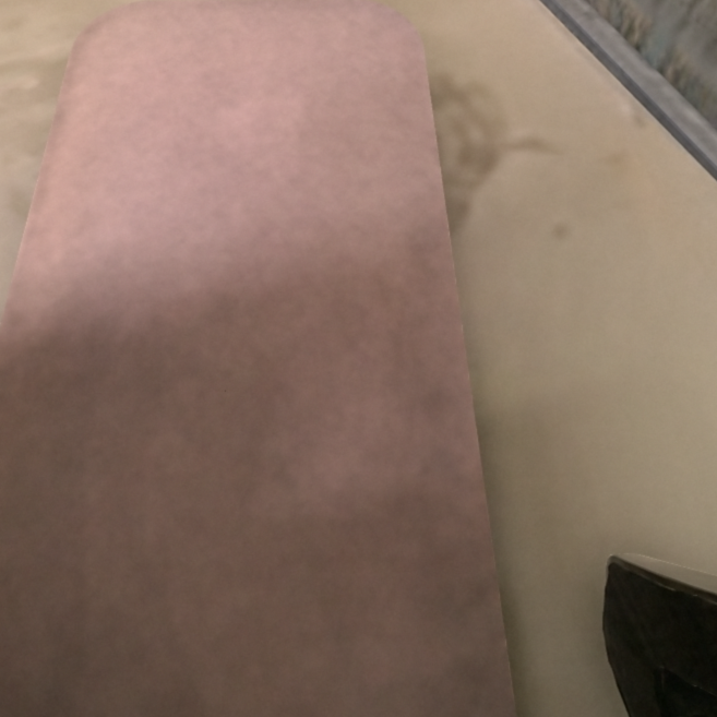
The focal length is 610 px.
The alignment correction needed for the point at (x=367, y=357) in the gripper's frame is 0.018 meters right and 0.028 meters up.
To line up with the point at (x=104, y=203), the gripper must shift left.
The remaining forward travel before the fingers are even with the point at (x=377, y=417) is 0.010 meters.
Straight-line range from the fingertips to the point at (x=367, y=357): 0.036 meters.
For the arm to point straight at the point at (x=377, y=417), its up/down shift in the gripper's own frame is 0.021 meters up.
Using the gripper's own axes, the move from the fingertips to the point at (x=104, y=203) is 0.024 meters left, 0.050 meters up and 0.030 meters forward.
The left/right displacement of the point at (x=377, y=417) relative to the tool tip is 0.019 meters right.
